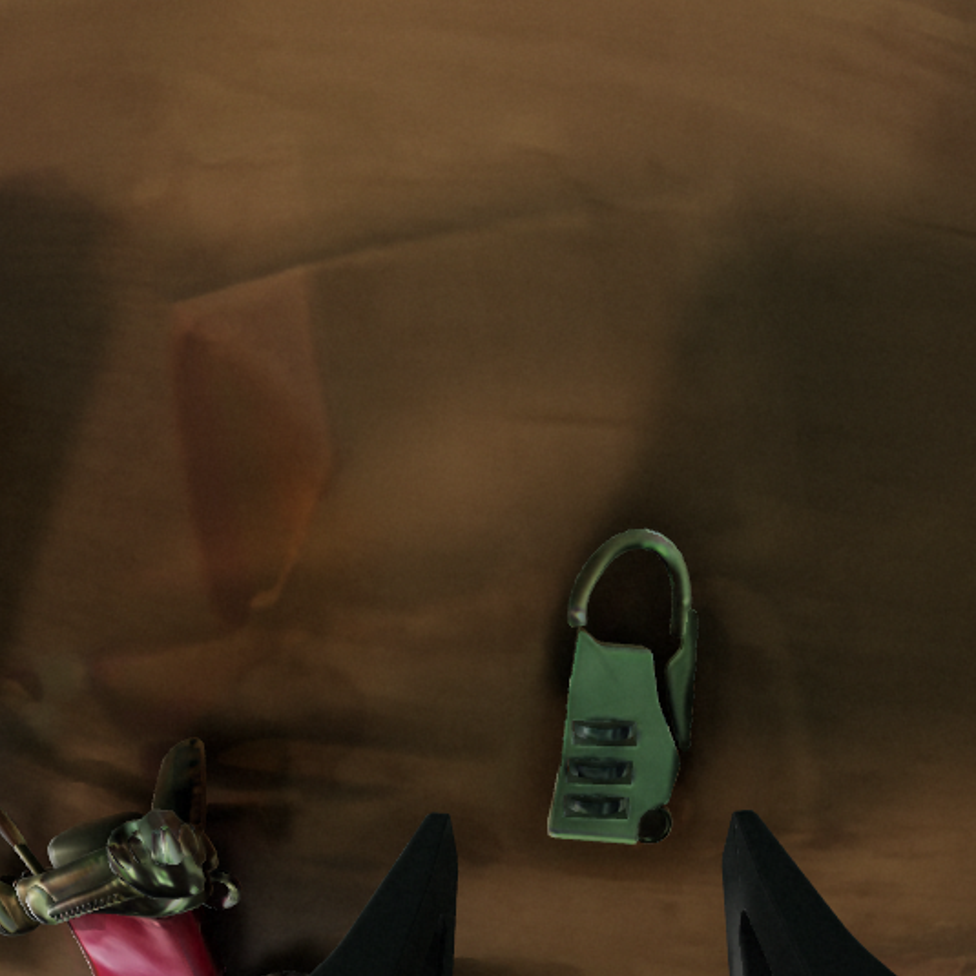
Would the hand remain short of the point at 630,612 following a 20mm forward move along its axis?
Answer: yes
How distant is the green combination padlock at pixel 602,705 from the gripper fingertips? Use millimeters.
Answer: The gap is 25mm.
The gripper should point straight at the point at 630,612. How far must it move in each in-plane direction? Use millimeters.
Answer: The offset is 8mm to the right and 14mm up.
